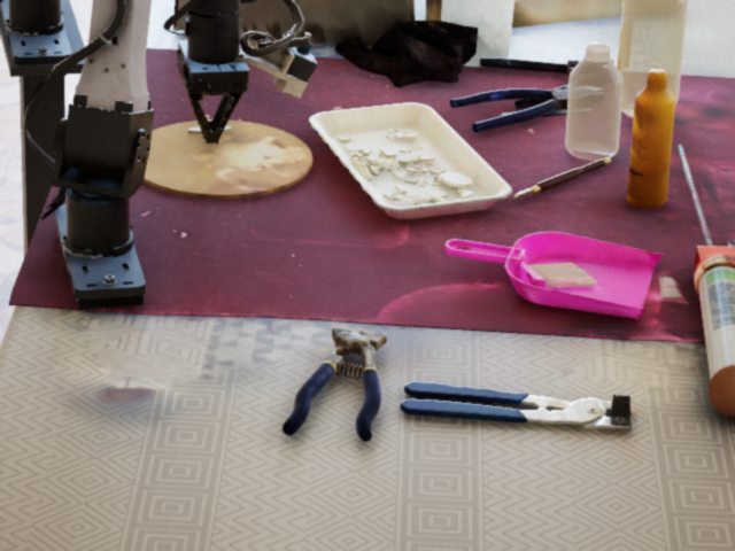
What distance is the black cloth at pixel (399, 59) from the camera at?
~2.94 metres
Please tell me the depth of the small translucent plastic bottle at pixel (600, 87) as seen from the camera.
~2.69 metres
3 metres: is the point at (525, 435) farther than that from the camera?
No
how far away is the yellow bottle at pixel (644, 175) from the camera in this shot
~2.60 metres
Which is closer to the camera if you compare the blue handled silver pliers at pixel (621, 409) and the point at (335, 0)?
The blue handled silver pliers at pixel (621, 409)
